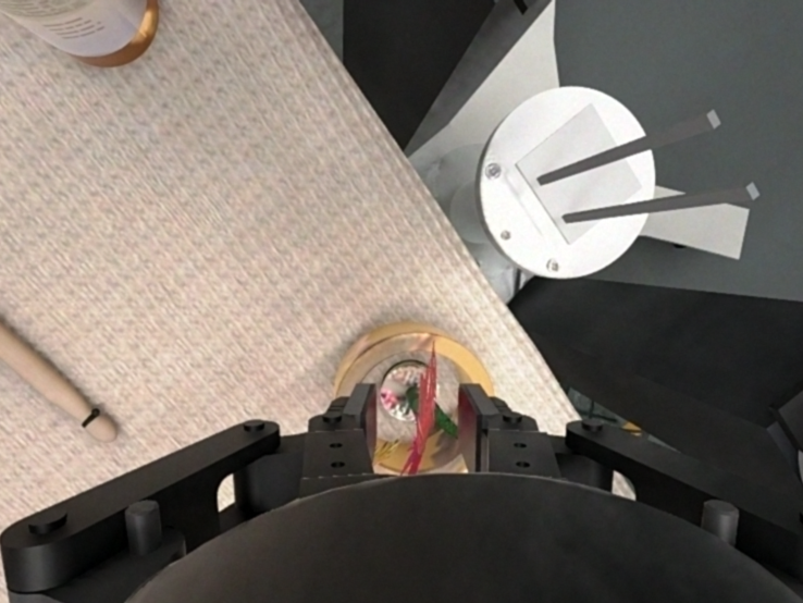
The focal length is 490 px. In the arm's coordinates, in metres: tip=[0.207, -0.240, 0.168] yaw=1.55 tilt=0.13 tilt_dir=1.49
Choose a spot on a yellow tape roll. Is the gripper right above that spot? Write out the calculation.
Yellow tape roll: pixel (468, 365)
Spot straight below the gripper: (386, 349)
Offset right in the picture ≈ 0.047 m
Offset up in the picture ≈ -0.010 m
Picture right, in the arm's axes = (cos(yaw), sin(yaw)) = (cos(1.55), sin(1.55)) = (0.021, 1.000)
Picture up, in the arm's axes = (-sin(yaw), cos(yaw)) = (-1.000, 0.021)
Move = offset right × picture right + offset up × picture up = 0.047 × (0.021, 1.000) + (-0.010) × (-1.000, 0.021) = (0.011, 0.047) m
New position = tip + move = (0.207, -0.240) + (0.011, 0.047) = (0.218, -0.193) m
Length of the move = √(0.011² + 0.047²) = 0.048 m
Lined up (within 0.02 m)? 0.048 ≥ 0.02, so no
